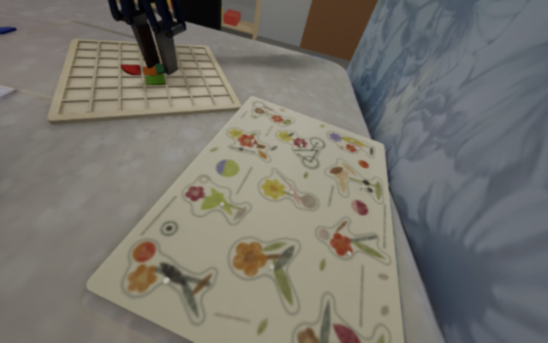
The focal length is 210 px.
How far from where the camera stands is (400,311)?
174mm

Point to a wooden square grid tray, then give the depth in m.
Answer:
[80, 100], 0.258 m

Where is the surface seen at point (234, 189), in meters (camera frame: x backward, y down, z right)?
(-0.219, 0.019, -0.042)

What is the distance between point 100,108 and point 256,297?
0.931ft

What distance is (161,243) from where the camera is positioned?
0.560 ft

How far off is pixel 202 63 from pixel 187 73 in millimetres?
48

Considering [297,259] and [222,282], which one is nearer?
[222,282]

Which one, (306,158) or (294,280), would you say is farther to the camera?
(306,158)

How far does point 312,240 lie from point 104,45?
46.2 centimetres

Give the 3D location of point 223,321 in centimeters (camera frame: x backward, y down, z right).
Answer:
(-14.6, 10.5, -3.5)

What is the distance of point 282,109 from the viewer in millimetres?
340

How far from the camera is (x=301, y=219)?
0.699ft

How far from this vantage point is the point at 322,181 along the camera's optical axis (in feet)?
0.830

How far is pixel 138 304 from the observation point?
0.468 feet

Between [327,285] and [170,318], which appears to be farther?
[327,285]

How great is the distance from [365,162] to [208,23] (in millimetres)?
711

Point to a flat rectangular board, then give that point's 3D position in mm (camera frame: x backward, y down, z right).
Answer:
(230, 312), at (-150, 101, -31)

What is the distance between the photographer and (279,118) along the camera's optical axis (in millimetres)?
320

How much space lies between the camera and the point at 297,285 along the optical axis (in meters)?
0.171
